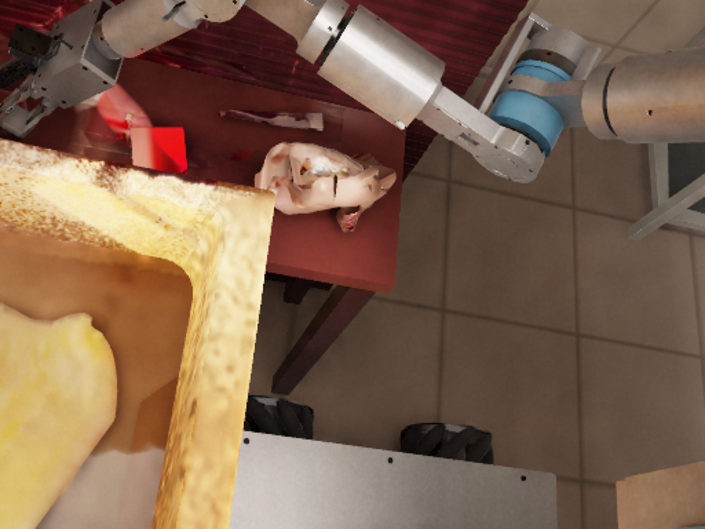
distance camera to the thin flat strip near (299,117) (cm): 99.6
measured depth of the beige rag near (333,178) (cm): 90.0
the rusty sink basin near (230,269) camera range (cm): 71.4
